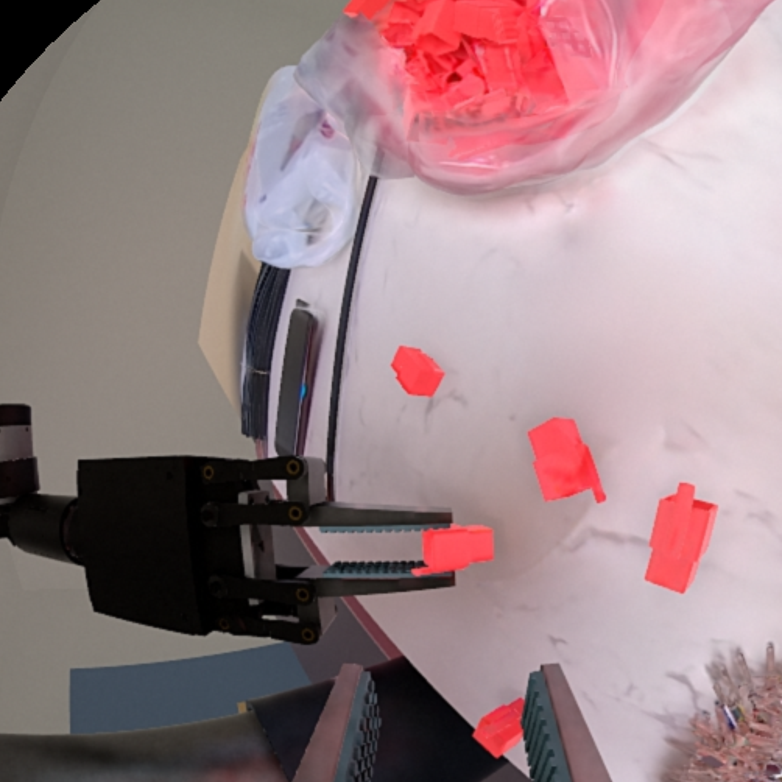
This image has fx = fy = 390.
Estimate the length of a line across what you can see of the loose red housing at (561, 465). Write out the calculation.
Actual span ≈ 2.3 cm
Edges: (535, 474), (591, 455)
Apparent span = √((591 − 535)² + (474 − 455)²) = 59 px
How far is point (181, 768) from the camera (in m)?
0.147
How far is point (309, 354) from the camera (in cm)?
34.4
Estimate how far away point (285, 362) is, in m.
0.396
